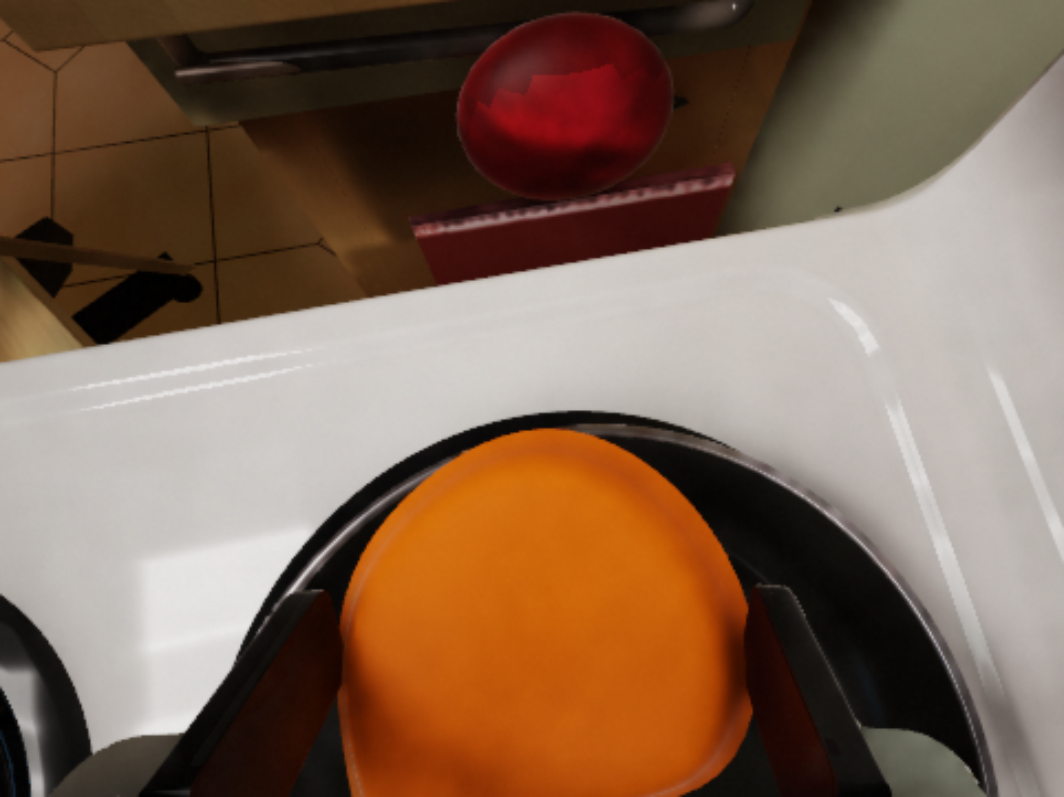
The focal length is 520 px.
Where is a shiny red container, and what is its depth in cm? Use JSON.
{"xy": [522, 113], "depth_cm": 34.4}
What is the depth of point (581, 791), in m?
0.088
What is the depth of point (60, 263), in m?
0.449
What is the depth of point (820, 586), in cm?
16.9
